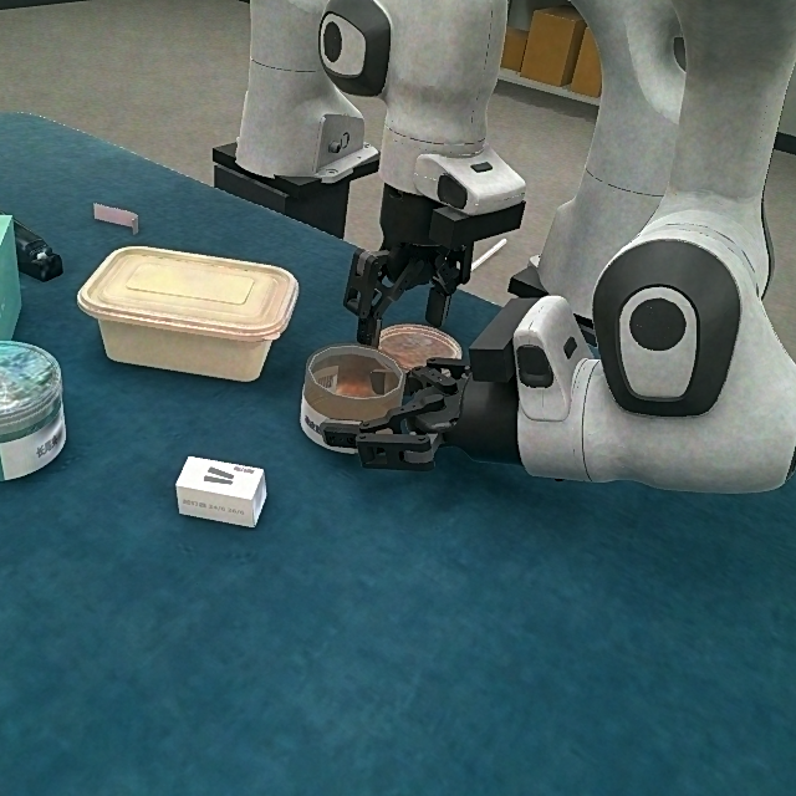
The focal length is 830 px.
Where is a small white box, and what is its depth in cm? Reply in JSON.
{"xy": [224, 488], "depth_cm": 59.4}
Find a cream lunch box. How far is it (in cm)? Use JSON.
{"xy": [197, 347], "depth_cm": 73.0}
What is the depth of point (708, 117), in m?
0.550
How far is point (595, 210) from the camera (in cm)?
85.8
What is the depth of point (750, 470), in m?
0.514
